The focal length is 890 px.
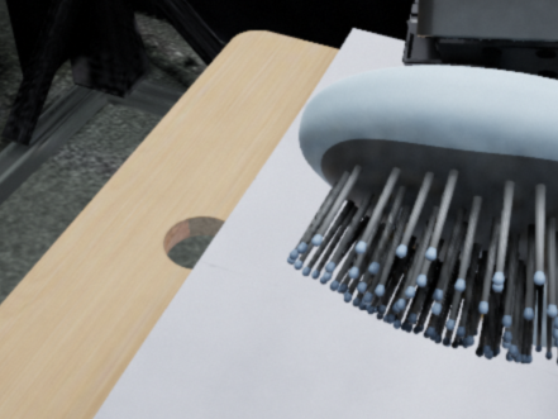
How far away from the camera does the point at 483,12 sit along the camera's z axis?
0.668 feet

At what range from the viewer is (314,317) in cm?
50.1

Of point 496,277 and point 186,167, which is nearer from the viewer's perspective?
point 496,277

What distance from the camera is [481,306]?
5.43 inches

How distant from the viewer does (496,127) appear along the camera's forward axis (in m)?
0.13

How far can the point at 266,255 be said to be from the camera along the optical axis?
0.54 meters

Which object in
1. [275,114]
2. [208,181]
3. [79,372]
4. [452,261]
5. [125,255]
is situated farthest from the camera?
[275,114]

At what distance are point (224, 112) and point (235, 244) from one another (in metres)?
0.16

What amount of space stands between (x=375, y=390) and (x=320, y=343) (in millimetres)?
41

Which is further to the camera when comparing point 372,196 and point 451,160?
point 372,196

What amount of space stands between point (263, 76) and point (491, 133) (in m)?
0.59

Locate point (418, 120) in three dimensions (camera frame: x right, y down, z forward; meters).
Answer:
(0.021, -0.013, 0.130)

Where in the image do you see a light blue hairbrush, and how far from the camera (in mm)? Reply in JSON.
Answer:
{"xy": [489, 218], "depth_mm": 146}

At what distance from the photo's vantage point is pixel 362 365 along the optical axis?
477 millimetres

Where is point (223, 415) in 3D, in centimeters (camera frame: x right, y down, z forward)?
(-2.8, 10.5, 45.2)

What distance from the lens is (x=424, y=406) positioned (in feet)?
1.50

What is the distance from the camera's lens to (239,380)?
0.47 metres

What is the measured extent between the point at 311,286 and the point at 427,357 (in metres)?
0.08
